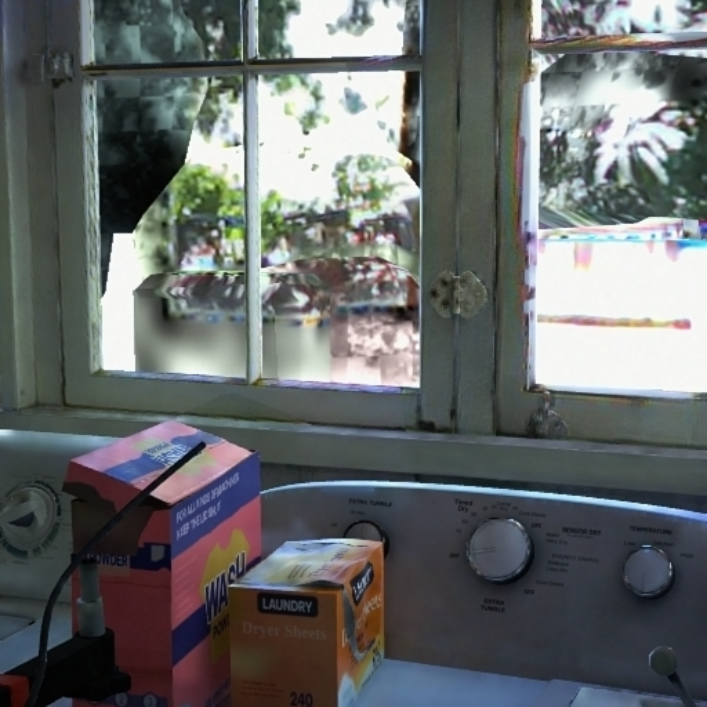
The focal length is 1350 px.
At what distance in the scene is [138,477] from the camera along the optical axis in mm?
1193

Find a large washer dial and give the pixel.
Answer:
(28, 514)

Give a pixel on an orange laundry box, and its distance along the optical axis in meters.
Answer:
[269, 628], 1.247 meters

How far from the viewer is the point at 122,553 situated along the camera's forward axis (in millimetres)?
1186

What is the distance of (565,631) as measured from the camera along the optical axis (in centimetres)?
135.8

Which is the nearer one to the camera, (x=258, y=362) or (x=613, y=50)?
(x=613, y=50)

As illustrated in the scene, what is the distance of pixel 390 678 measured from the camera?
4.445ft

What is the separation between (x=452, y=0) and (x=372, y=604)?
2.477 ft

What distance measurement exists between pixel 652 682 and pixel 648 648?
0.033 metres

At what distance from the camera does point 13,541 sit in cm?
159.5

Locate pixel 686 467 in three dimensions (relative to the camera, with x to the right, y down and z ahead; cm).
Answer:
(39.0, 13.3, 158.3)

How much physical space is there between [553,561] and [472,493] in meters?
0.115

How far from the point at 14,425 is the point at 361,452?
526 millimetres

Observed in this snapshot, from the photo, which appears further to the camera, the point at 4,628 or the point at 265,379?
the point at 265,379

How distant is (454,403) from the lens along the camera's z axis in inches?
67.56

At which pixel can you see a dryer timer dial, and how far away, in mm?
(490, 550), 1395 mm

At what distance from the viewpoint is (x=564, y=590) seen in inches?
54.09

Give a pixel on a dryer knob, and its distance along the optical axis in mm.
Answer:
(653,584), 1327 mm

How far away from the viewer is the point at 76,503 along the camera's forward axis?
1.195m

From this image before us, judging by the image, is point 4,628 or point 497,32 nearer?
point 4,628

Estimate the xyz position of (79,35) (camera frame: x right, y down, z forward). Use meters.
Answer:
(-0.375, -0.435, 1.847)
